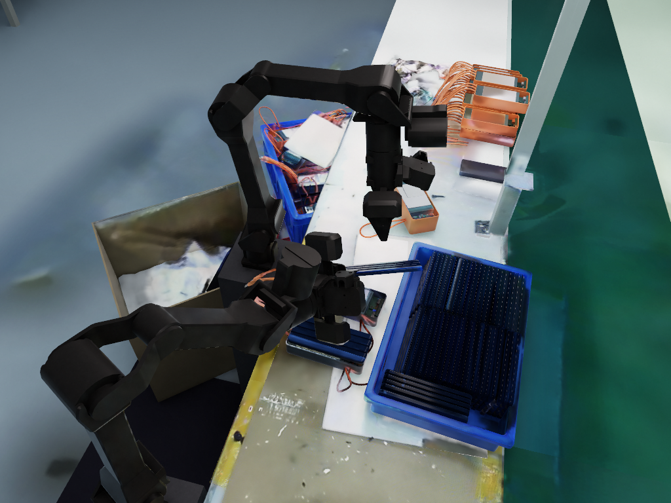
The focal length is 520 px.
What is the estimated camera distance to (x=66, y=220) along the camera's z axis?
2.230m

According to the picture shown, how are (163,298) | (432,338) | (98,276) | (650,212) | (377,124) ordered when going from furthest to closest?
(98,276)
(163,298)
(650,212)
(432,338)
(377,124)

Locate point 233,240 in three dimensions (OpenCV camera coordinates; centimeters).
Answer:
(-38.0, -4.3, 194.8)

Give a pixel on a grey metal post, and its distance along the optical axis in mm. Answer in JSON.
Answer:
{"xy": [564, 31], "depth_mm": 888}

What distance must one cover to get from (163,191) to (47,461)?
1218mm

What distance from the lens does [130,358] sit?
5.883 feet

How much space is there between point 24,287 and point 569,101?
202.7 cm

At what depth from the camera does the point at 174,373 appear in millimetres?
1626

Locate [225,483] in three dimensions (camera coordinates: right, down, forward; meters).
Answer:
(-0.172, 0.363, 0.818)

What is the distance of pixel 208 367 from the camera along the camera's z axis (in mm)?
1696

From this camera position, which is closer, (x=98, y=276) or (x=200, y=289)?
(x=200, y=289)

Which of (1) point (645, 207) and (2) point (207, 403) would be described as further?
(2) point (207, 403)

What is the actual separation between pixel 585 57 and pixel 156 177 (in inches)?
72.42

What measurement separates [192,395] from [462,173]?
110.1 centimetres

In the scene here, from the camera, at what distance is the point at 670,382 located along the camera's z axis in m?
0.967

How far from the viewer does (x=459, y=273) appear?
103.8 cm

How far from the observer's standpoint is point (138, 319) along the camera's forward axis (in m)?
0.556

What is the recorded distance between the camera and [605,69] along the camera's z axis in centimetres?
176.0
